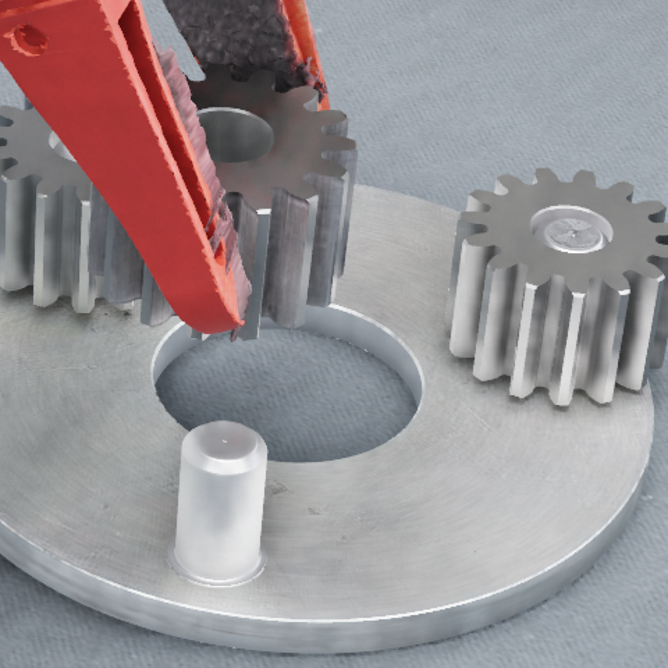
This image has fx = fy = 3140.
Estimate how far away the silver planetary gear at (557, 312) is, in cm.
61.9
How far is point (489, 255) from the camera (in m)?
0.581
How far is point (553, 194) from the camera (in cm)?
59.5
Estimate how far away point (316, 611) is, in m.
0.535
